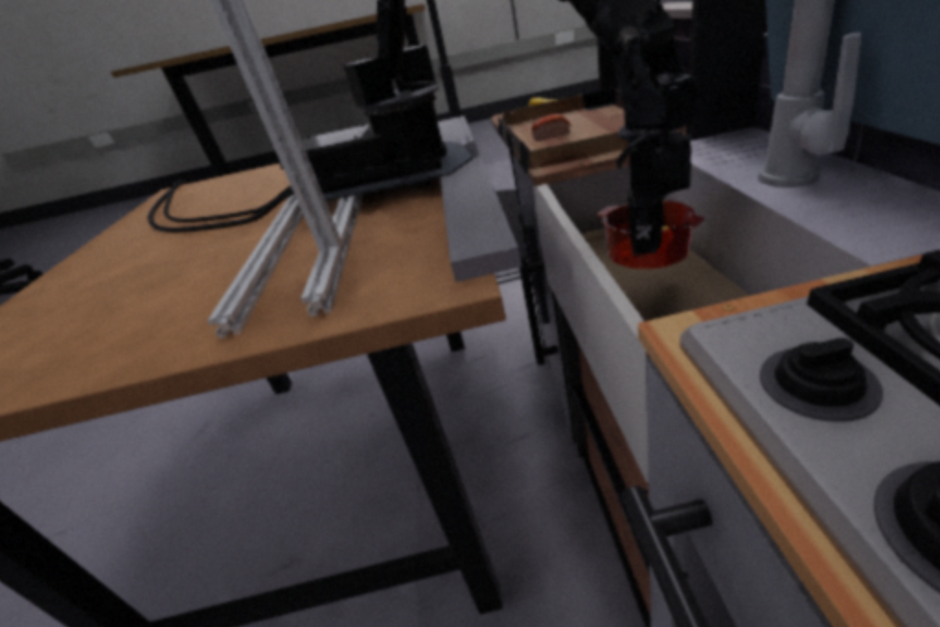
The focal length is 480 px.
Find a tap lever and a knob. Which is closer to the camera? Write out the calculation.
Tap lever: pixel (821, 131), depth ≈ 38.3 cm
Knob: pixel (841, 383), depth ≈ 21.1 cm
Depths: 21.1 < 38.3
Closer to the camera: knob
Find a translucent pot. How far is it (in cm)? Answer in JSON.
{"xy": [676, 212], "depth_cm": 48.7}
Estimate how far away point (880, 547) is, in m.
0.165
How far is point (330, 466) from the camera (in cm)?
96.8
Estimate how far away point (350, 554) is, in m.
0.800
